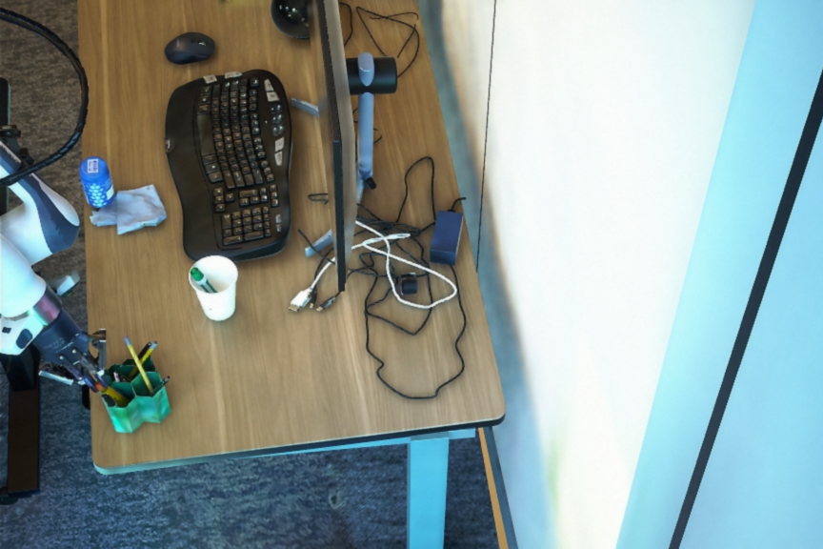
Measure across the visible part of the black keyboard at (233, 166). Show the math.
Real size ≈ 24.4 cm
Endpoints: (171, 173), (291, 160)
Apparent size = √((291 - 171)² + (173 - 160)²) = 121 px
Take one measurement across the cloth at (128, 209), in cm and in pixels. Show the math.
Real size ≈ 14.2 cm
Endpoints: (90, 219), (161, 202)
Apparent size = √((161 - 90)² + (219 - 202)²) = 73 px
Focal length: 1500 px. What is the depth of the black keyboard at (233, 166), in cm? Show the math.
Depth = focal length × real size / apparent size = 1500 × 24.4 / 121 = 302.5 cm
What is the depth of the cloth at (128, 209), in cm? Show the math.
Depth = focal length × real size / apparent size = 1500 × 14.2 / 73 = 291.8 cm
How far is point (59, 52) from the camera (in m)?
4.225
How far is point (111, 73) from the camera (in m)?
3.186
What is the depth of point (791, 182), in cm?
125.1
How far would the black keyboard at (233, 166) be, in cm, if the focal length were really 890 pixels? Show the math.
Depth = focal length × real size / apparent size = 890 × 24.4 / 121 = 179.5 cm
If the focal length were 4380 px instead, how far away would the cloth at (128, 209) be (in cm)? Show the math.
Depth = focal length × real size / apparent size = 4380 × 14.2 / 73 = 852.0 cm
